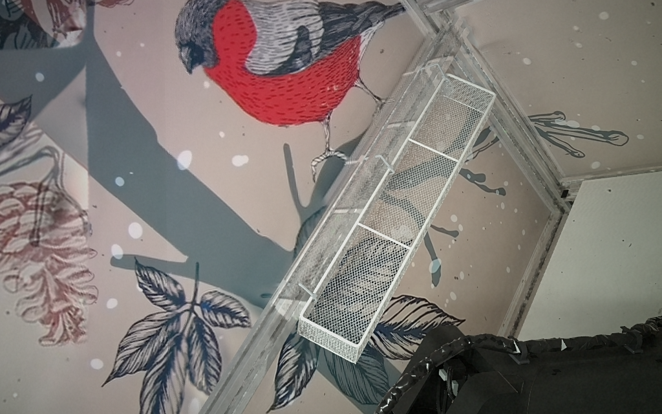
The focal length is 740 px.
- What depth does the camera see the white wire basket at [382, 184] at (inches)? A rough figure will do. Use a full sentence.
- The white wire basket at [382, 184] lies at roughly 39 in from the camera.
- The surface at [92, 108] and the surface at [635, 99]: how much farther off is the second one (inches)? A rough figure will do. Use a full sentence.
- The additional distance from the camera to the surface at [635, 99], beyond the surface at [92, 108], is 13 in.
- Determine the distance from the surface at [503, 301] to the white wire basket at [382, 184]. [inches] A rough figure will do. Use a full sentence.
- distance from the surface at [503, 301] to the white wire basket at [382, 184] is roughly 15 in
